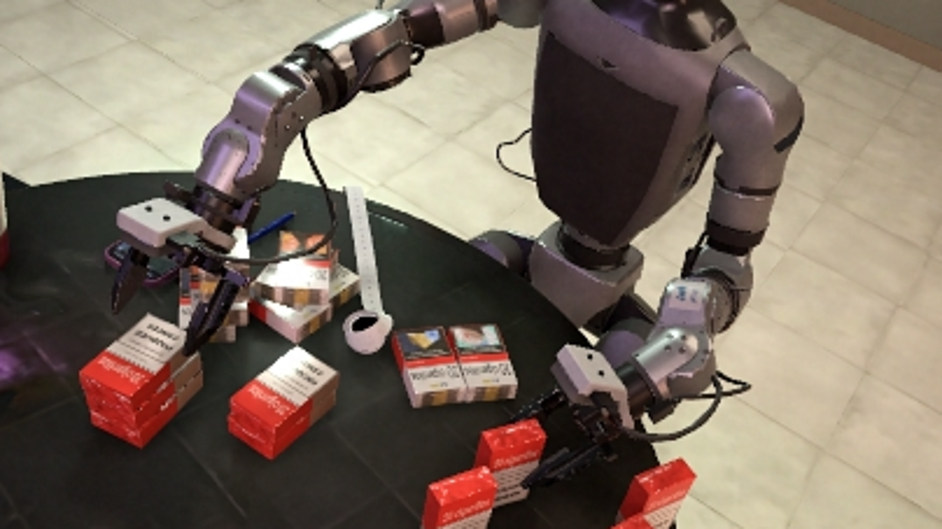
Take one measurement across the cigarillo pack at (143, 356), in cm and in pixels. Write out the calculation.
Actual size ≈ 9.4 cm
Edges: (100, 397), (176, 326)
Size in the image = sqrt((176 - 100)^2 + (397 - 326)^2) = 104 px
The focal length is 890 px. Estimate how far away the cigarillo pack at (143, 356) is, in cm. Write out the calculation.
Depth = focal length * actual size / size in the image = 890 * 9.4 / 104 = 80.4 cm
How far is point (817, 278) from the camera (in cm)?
244.3
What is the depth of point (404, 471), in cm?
85.6
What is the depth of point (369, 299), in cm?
102.0
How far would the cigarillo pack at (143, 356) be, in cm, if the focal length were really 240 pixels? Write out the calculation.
Depth = focal length * actual size / size in the image = 240 * 9.4 / 104 = 21.7 cm
